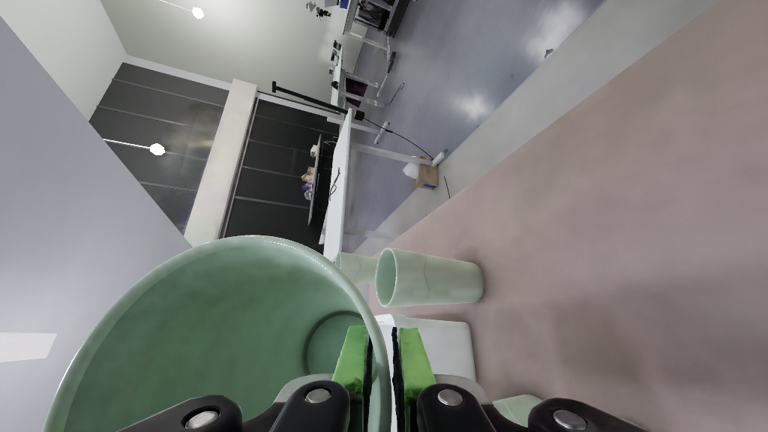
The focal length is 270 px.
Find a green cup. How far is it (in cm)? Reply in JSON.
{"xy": [454, 277], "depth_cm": 41.0}
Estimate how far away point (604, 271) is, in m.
0.277
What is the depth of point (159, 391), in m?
0.096
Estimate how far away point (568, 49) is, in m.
1.378
